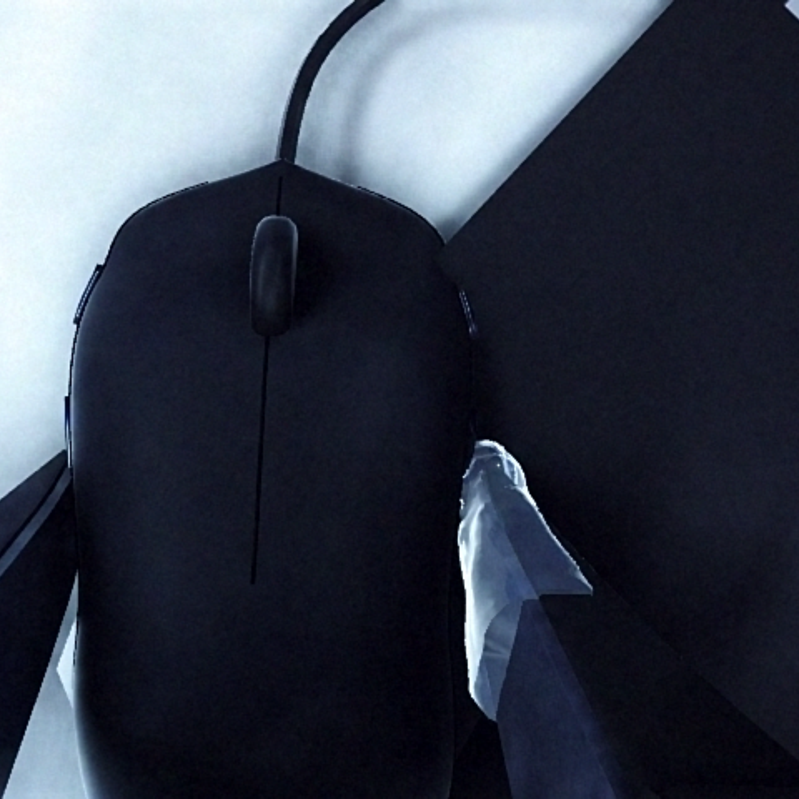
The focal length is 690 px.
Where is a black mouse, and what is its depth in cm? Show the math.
Pixel: (217, 397)
Endpoints: (73, 478), (462, 478)
Apparent size = 462 - 73 = 389 px
Physical size ≈ 5.7 cm
Distance = focal length · physical size / apparent size = 690 · 5.7 / 389 = 10.1 cm
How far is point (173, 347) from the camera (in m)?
0.099
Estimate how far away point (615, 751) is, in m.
0.064
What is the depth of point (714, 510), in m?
0.119
